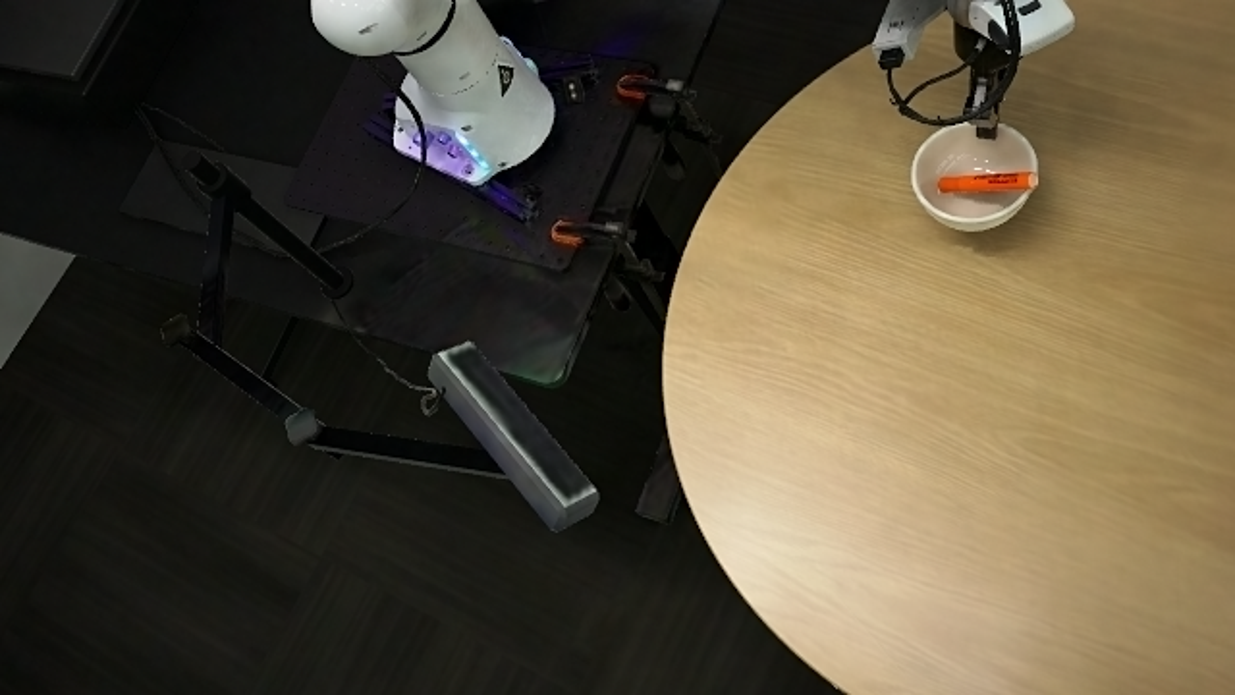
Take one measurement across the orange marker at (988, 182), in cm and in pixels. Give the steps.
Real size ≈ 8.8 cm
Endpoints: (959, 184), (1037, 179)
Apparent size = √((1037 - 959)² + (184 - 179)²) = 78 px
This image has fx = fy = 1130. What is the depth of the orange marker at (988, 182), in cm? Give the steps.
Distance = focal length · real size / apparent size = 1130 · 8.8 / 78 = 127.5 cm
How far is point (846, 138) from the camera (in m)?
1.395
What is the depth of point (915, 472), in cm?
120.4
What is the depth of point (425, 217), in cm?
146.9
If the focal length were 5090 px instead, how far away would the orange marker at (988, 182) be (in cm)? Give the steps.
Distance = focal length · real size / apparent size = 5090 · 8.8 / 78 = 574.3 cm
